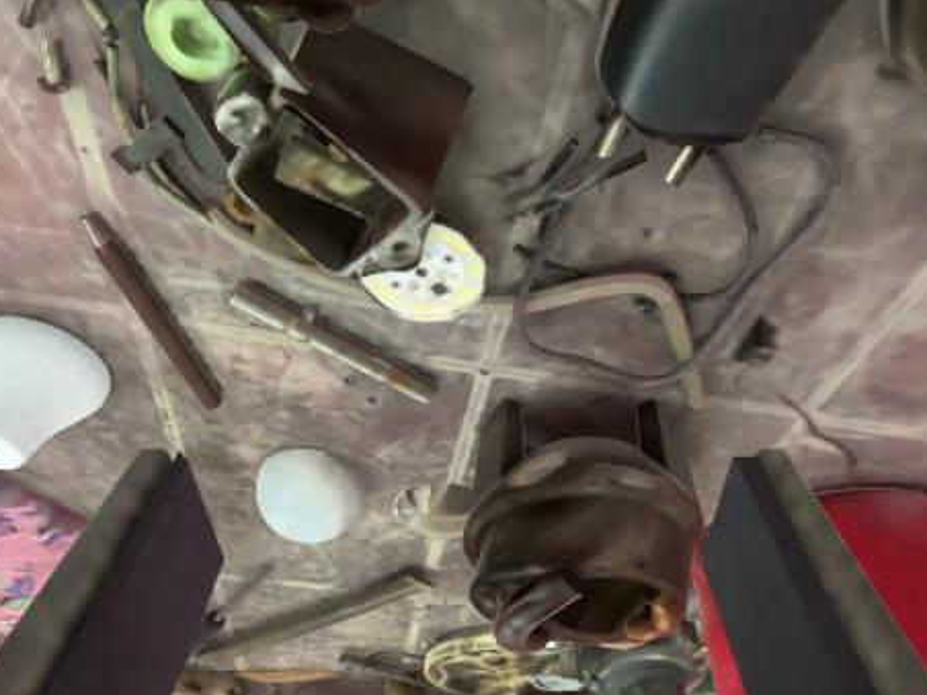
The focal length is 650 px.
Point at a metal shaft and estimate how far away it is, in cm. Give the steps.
Location: (327, 345)
Edges: (233, 288), (436, 393)
Span in the image = sqrt((436 - 233)^2 + (393 - 288)^2) = 229 px
Physical span ≈ 9.1 cm
Distance from the camera = focal length * physical span / span in the image = 650 * 9.1 / 229 = 25.8 cm
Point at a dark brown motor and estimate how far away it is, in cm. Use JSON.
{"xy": [579, 523], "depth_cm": 23.7}
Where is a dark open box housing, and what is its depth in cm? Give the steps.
Location: (329, 126)
Edges: (213, 110), (436, 177)
Span in the image = sqrt((436 - 213)^2 + (177 - 110)^2) = 233 px
Physical span ≈ 5.3 cm
Distance from the camera = focal length * physical span / span in the image = 650 * 5.3 / 233 = 14.8 cm
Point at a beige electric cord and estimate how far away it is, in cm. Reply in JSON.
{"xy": [579, 285], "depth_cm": 23.0}
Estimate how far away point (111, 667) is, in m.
0.066
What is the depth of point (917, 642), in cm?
27.3
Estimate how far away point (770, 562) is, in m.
0.072
